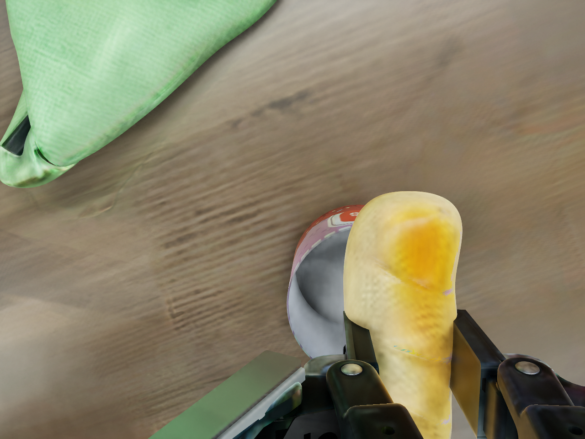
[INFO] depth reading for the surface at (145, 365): 26.7 centimetres
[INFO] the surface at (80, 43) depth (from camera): 20.4 centimetres
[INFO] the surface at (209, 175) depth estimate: 24.7 centimetres
